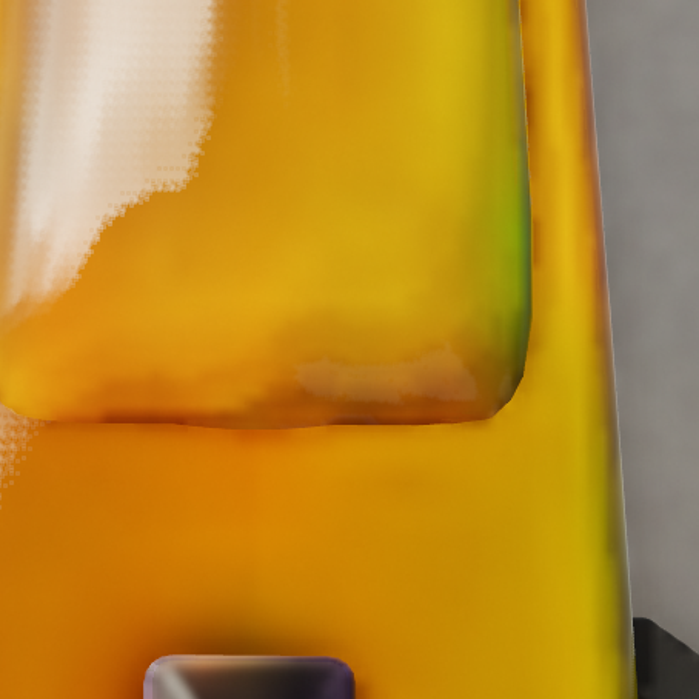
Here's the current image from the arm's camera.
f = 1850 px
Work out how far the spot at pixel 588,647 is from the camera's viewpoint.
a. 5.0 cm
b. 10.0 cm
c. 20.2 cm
b. 10.0 cm

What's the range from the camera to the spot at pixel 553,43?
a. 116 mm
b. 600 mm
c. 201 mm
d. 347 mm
a. 116 mm

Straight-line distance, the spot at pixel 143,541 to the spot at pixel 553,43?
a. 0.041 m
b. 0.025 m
a. 0.041 m

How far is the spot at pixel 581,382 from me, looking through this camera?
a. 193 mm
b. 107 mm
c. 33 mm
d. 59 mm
b. 107 mm

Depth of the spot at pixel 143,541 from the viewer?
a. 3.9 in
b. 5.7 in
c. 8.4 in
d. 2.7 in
a. 3.9 in

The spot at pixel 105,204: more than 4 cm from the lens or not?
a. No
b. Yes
b. Yes

